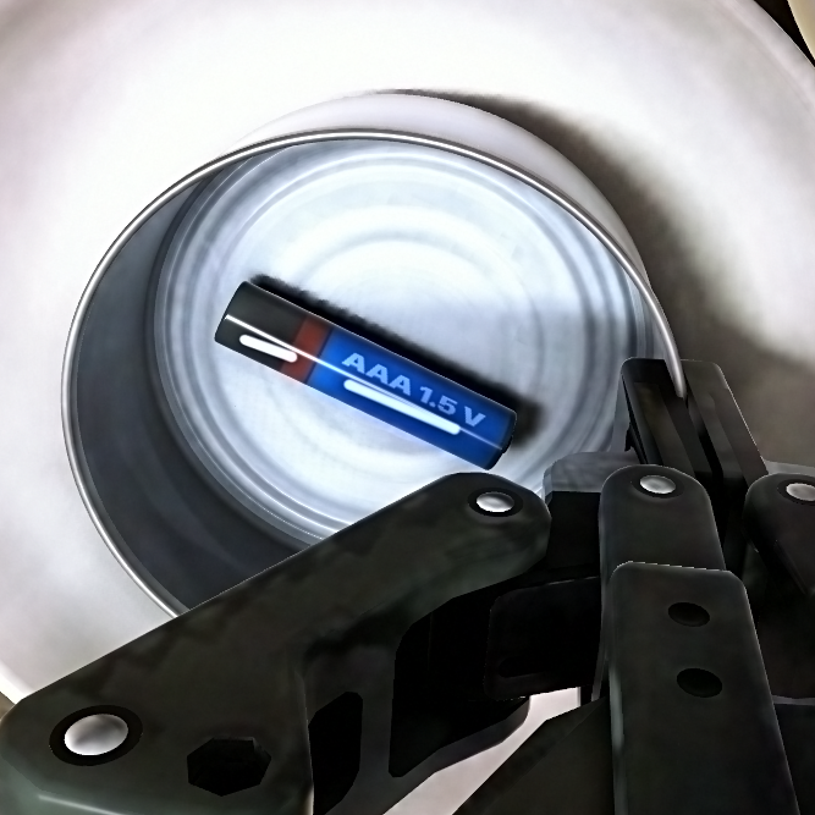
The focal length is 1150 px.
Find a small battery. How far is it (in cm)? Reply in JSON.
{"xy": [375, 373], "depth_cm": 17.6}
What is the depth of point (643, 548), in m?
0.112
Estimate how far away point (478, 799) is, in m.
0.086
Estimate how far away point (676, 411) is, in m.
0.148
